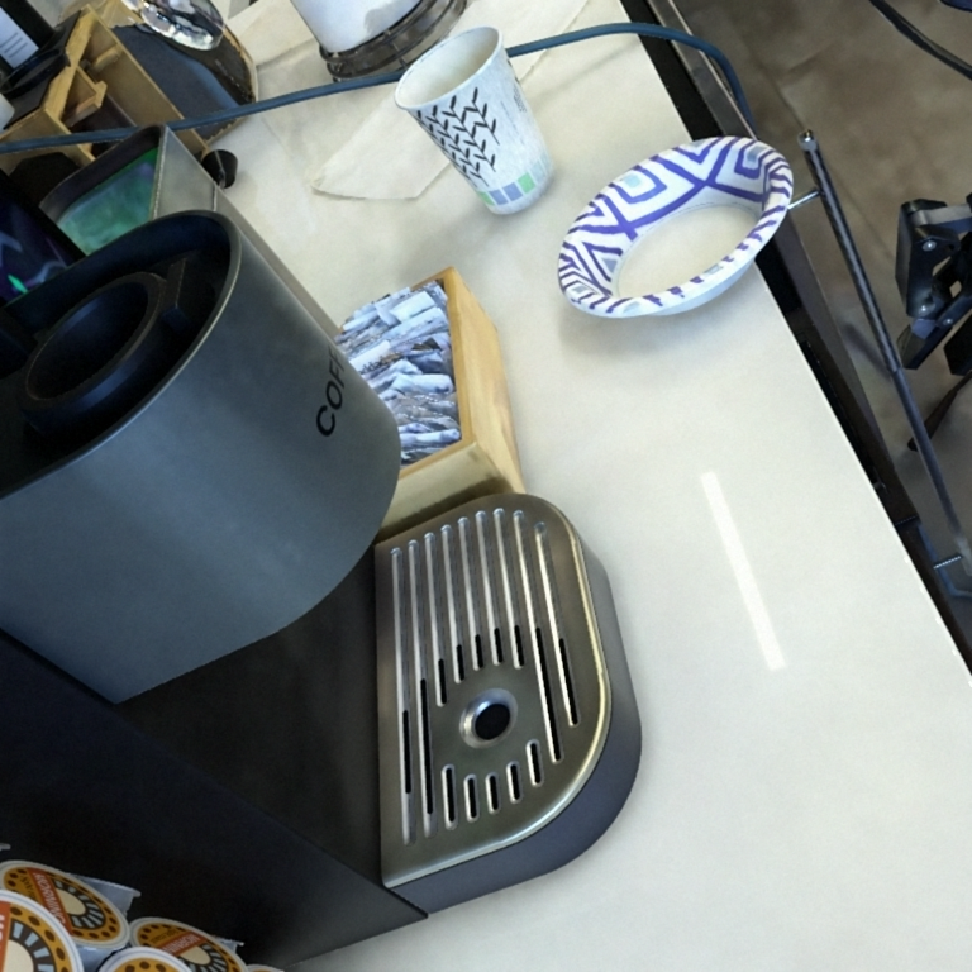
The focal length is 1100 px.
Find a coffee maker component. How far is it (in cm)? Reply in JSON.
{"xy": [501, 682], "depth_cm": 50.9}
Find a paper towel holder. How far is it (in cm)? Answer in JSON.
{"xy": [337, 62], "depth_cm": 113.2}
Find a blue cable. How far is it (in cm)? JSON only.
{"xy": [704, 47], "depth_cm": 91.8}
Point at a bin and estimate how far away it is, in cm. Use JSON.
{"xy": [180, 174], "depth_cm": 67.9}
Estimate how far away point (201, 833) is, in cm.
43.0
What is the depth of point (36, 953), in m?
0.329
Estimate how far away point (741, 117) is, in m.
0.862
